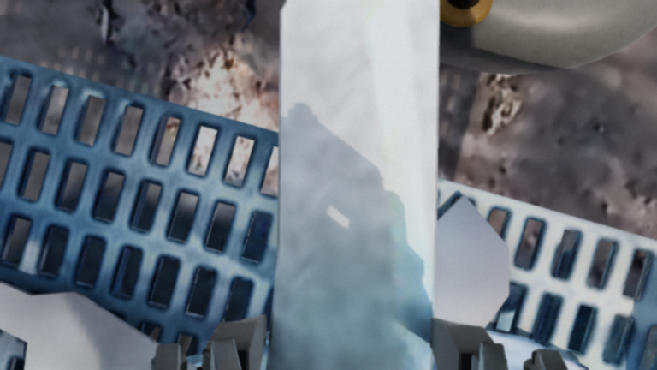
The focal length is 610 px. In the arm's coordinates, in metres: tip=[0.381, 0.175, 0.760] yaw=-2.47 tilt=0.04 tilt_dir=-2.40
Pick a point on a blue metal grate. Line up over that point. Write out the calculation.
Blue metal grate: pixel (97, 163)
Where the gripper would land: (311, 186)
Gap right in the image ≈ -0.122 m
Gap up in the image ≈ 0.056 m
Image right, in the arm's axes = (cos(yaw), sin(yaw)) = (cos(-2.47), sin(-2.47)) = (-0.783, -0.622)
Image up, in the arm's axes = (-sin(yaw), cos(yaw)) = (0.622, -0.783)
Move = gap right × image right + gap up × image up = -0.122 × (-0.783, -0.622) + 0.056 × (0.622, -0.783) = (0.130, 0.032) m
Target = tip + move = (0.381, 0.175) + (0.130, 0.032) = (0.511, 0.207) m
Distance to move = √(0.130² + 0.032²) = 0.134 m
Already lined up (within 0.02 m)? 0.134 ≥ 0.02, so no
